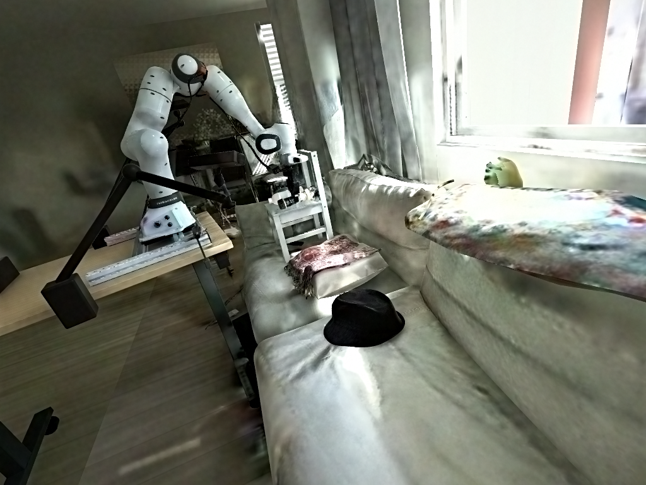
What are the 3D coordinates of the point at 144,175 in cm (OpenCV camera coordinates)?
(-51.1, -19.3, 86.1)

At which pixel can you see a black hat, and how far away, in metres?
[365, 323], 0.972 metres

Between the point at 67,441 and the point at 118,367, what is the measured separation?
0.46 meters

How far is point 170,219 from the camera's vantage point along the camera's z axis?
1.19 meters

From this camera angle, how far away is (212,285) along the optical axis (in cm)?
138.5

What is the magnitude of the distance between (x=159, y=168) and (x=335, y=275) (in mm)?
774

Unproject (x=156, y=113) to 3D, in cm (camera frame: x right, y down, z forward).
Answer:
(-61.6, -47.6, 111.4)

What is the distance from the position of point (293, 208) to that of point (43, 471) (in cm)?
161.0

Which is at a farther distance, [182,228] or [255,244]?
[255,244]

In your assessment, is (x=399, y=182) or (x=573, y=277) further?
(x=399, y=182)

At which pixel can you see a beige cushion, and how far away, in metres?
(348,279), 1.170 metres

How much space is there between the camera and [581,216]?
54.7cm

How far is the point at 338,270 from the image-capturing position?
3.808 ft

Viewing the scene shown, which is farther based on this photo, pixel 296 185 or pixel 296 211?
pixel 296 211

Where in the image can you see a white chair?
[294, 215]

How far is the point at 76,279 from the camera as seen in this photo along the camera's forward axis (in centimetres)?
87.6

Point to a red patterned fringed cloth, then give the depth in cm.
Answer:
(331, 259), 120.0 cm

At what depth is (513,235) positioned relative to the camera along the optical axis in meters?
0.61

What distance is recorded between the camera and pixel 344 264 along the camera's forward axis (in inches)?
46.49

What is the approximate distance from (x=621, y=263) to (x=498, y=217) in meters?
0.25

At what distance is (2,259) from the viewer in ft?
3.92
